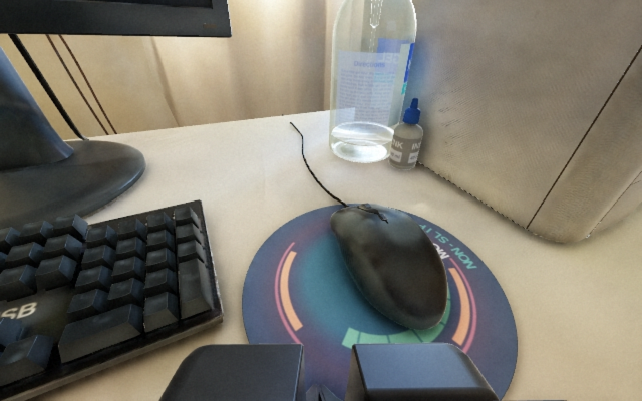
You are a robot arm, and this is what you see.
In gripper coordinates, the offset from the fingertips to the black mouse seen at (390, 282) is 4.7cm to the right, 3.9cm up and 3.9cm forward.
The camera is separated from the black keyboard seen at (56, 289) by 17.3cm.
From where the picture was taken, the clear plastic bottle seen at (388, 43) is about 27.3cm away.
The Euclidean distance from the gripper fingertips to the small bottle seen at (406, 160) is 27.6cm.
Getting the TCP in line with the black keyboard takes 17.4cm to the left and 2.9cm up.
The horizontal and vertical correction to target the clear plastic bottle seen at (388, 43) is 7.8cm to the right and 22.3cm up.
